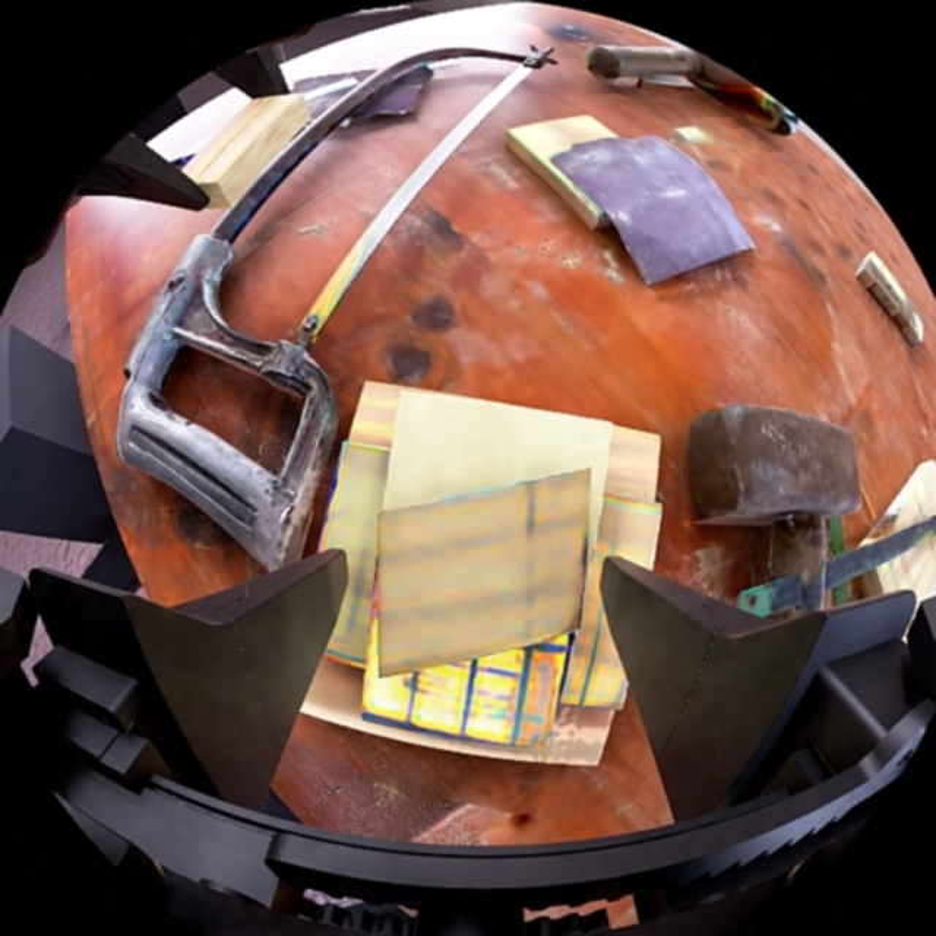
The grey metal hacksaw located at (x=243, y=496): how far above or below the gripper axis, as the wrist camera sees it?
Up: 8 mm.
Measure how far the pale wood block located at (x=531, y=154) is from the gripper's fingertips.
240 mm.
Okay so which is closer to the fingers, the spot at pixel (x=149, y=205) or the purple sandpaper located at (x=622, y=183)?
The purple sandpaper located at (x=622, y=183).
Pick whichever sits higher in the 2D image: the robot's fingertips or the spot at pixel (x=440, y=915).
The robot's fingertips.
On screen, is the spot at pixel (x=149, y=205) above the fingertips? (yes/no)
Yes.
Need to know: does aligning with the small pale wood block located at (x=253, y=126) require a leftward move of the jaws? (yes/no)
Yes.
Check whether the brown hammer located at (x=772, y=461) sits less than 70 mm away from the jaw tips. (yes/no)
No.
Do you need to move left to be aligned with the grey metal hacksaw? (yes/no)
Yes.
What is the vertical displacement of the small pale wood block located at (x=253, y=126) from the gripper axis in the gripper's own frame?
Up: 177 mm.
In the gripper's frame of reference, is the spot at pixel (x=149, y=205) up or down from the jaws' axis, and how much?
Up: 207 mm.
